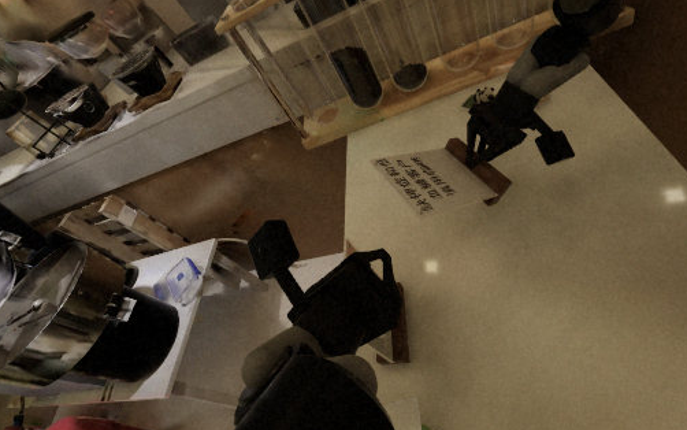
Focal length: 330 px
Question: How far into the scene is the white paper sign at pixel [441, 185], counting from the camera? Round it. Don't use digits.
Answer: Fifty centimetres.

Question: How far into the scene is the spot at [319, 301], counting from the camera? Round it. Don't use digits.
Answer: Twenty-nine centimetres.

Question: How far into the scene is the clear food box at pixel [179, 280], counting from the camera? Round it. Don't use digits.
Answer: One hundred fifty-one centimetres.

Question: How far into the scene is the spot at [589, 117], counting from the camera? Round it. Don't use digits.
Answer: Sixty-three centimetres.

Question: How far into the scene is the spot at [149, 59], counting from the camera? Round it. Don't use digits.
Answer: One hundred eight centimetres.

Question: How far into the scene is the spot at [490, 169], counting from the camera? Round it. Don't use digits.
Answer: Fifty-three centimetres.

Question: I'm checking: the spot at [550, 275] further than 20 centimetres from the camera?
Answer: Yes.

